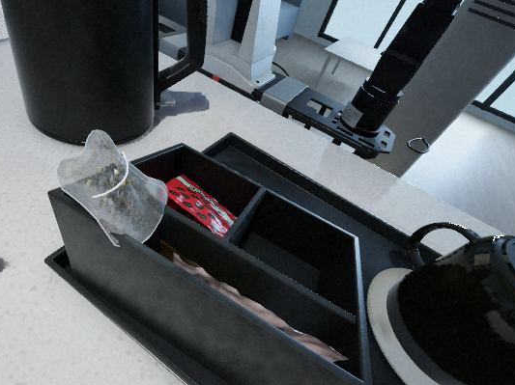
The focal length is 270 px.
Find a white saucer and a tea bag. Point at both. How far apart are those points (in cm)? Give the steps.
White saucer: pixel (378, 318), depth ≈ 21.9 cm
Tea bag: pixel (139, 215), depth ≈ 13.0 cm
Difference across the image ≈ 18.6 cm
Depth difference = 21.9 − 13.0 = 8.9 cm
Distance = √(difference across the image² + depth difference²) = √(18.6² + 8.9²) = 20.6 cm
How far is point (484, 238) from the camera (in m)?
0.181
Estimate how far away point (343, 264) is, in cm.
19.3
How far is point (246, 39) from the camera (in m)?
0.557
